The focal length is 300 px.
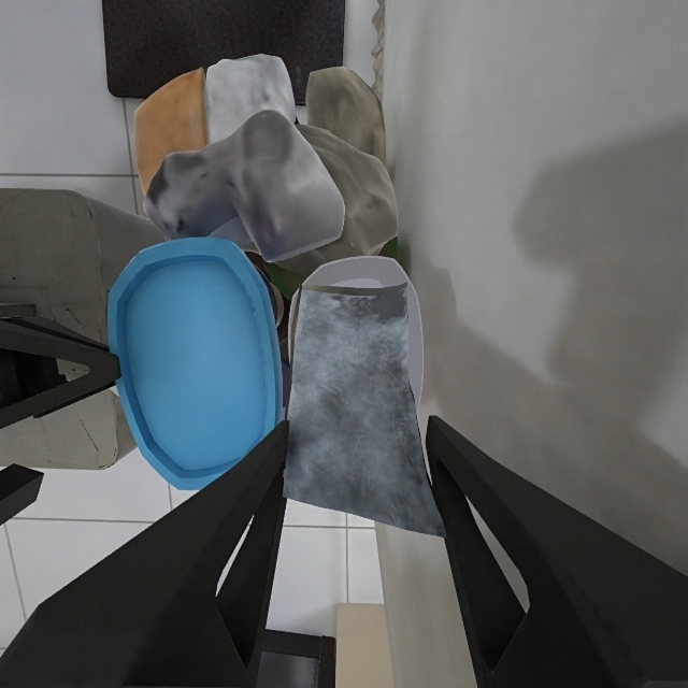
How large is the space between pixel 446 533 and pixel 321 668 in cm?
113.7

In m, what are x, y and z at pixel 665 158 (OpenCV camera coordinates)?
(0.070, -0.041, 0.066)

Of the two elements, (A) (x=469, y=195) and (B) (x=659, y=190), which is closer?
(B) (x=659, y=190)

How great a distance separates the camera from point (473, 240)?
0.17 meters

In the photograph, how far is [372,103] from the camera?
38.8 centimetres

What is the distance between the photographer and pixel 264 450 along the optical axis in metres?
0.09

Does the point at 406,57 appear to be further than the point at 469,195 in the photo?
Yes

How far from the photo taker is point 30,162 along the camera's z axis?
2.379ft

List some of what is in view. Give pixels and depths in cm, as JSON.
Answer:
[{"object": "grey rectangular sheet", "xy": [368, 390], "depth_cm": 12.0}]

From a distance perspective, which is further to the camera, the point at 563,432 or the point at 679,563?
the point at 563,432

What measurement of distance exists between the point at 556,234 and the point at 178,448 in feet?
0.76

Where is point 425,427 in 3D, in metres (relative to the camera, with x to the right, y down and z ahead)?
(0.071, 0.073, 0.265)

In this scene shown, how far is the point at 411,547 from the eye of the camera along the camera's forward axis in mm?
315

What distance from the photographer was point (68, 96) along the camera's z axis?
700 mm

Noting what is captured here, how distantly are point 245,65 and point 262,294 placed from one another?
299 millimetres

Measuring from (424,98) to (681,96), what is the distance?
28.1 centimetres

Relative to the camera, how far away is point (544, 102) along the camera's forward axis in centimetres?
10.8

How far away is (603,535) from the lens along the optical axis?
0.166 ft
